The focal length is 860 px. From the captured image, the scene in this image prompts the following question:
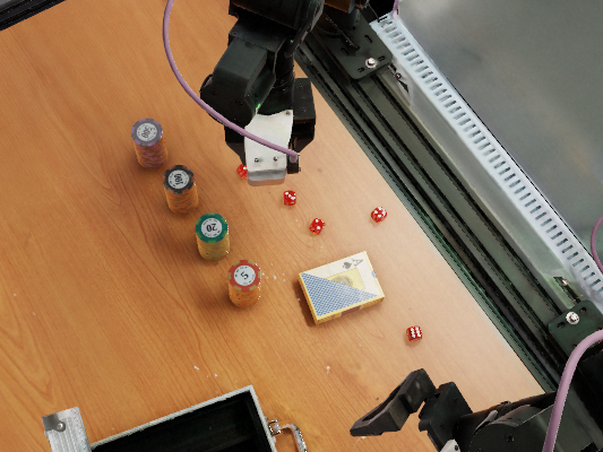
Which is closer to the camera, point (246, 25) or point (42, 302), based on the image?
point (246, 25)

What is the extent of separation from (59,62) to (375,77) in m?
0.44

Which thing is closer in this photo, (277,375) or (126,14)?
(277,375)

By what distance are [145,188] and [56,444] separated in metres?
0.43

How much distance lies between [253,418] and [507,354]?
0.32 meters

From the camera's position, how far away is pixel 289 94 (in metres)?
0.92

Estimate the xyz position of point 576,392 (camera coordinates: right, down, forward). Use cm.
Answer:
(20.6, 12.5, 64.8)

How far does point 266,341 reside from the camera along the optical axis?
1054 millimetres

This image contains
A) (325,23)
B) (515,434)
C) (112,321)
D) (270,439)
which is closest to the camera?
(515,434)

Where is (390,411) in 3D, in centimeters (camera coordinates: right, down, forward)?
(7.5, 15.5, 71.6)

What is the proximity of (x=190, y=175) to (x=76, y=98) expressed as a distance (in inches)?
9.08

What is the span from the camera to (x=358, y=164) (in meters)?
1.15

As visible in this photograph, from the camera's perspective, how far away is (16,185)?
1.11m

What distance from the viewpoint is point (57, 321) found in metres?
1.05

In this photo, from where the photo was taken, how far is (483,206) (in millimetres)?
1138

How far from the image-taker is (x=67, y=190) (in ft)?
3.65

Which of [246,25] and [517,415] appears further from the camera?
[246,25]

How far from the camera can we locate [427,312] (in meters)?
1.08

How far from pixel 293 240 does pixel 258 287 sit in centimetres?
10.8

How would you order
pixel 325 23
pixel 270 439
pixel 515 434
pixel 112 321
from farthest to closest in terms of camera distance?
pixel 325 23, pixel 112 321, pixel 270 439, pixel 515 434

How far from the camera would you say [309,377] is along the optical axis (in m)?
1.04

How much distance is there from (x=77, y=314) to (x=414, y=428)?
1.423ft

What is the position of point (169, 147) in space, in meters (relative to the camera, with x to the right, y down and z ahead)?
(-0.178, -0.105, 1.144)
